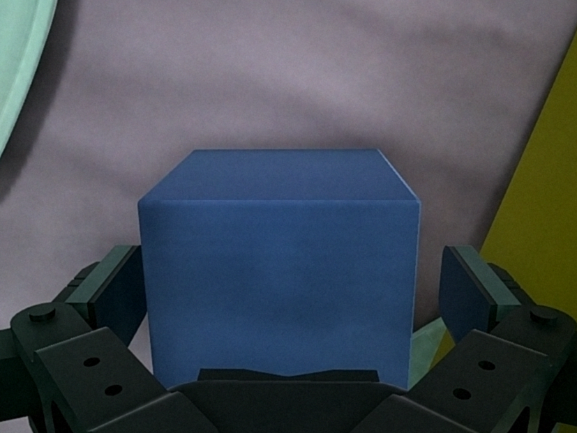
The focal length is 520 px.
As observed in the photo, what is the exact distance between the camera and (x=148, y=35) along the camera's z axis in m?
0.170

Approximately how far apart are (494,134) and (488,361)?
120 millimetres

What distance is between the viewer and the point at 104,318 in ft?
0.391

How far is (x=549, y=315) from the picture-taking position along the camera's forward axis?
10.2 cm

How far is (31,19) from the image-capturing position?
6.33 inches

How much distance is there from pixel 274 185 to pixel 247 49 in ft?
0.200

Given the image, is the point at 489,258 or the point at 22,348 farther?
the point at 489,258

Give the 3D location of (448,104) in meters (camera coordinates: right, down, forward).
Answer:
(0.055, -0.038, 0.178)

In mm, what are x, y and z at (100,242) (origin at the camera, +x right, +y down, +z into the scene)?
(-74, 10, 203)

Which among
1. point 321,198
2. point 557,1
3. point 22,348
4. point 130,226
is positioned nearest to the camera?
point 22,348

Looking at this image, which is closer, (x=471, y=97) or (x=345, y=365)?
(x=345, y=365)

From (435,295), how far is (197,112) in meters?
0.118

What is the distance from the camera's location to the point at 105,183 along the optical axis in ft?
0.632

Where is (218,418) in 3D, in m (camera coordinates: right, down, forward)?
(-0.011, 0.030, 0.079)

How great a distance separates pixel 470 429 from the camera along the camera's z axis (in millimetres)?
67

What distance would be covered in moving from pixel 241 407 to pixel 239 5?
0.129m

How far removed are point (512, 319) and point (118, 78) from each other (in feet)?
0.467

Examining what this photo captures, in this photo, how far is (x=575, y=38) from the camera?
16.4 centimetres

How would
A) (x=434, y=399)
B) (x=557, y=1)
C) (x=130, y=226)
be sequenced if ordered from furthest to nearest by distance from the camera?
(x=130, y=226)
(x=557, y=1)
(x=434, y=399)

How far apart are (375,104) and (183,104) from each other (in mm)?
66

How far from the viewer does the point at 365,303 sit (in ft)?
0.421

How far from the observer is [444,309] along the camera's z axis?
0.481 feet

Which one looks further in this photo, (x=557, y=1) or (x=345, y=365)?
(x=557, y=1)
